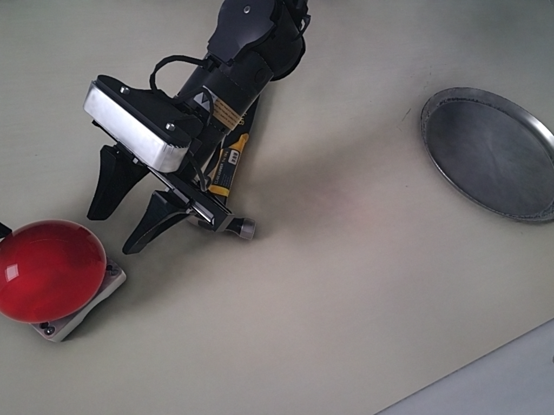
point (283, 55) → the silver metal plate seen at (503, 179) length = 417 mm.
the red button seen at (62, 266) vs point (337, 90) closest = The red button seen at (62, 266).
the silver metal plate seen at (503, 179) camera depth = 520 mm.
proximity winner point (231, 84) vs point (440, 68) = Point (231, 84).
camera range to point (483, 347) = 386 mm.
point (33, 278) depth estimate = 264 mm.
